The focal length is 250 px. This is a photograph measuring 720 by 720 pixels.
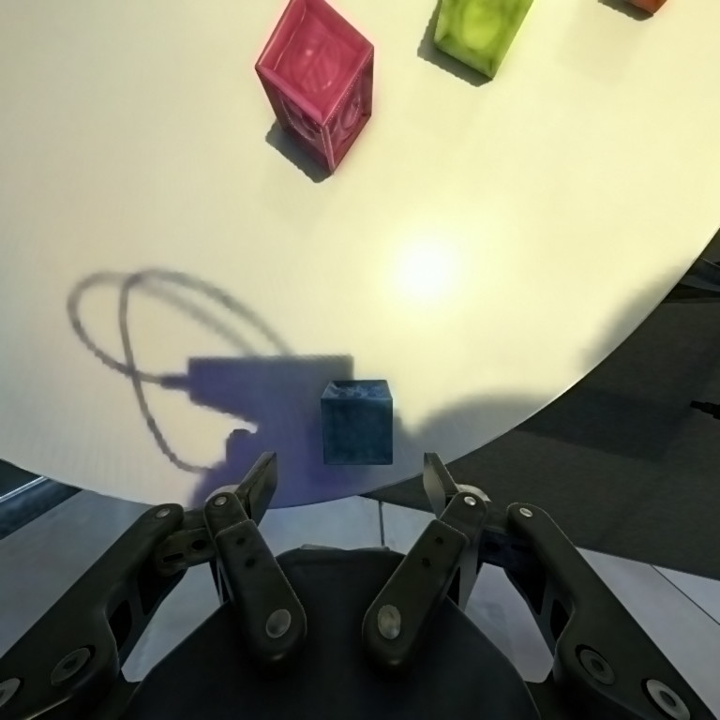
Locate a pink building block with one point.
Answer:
(302, 87)

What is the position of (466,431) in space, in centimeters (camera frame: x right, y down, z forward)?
(10.4, 7.0, 24.5)

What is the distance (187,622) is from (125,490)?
0.539 m

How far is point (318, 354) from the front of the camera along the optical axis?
23.5cm

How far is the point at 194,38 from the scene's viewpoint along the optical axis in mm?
196

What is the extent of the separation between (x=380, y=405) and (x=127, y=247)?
0.260 metres

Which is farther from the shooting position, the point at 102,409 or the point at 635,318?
the point at 102,409

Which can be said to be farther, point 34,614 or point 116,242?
point 34,614

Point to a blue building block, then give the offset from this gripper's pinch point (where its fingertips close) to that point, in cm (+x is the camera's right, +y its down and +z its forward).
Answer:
(365, 420), offset (0.9, -1.4, 3.1)

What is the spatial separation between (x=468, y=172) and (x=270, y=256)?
0.180 metres

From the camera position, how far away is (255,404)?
245mm

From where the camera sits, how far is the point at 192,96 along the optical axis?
0.202 meters

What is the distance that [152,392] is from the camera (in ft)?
0.804

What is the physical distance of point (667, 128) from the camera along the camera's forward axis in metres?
0.199

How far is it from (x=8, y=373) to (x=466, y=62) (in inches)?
19.30

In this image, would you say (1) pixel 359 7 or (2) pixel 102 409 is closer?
(1) pixel 359 7

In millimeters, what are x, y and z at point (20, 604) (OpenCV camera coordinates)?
(-696, 500, 515)

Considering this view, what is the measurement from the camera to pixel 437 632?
59 mm

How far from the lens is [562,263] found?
0.217 meters
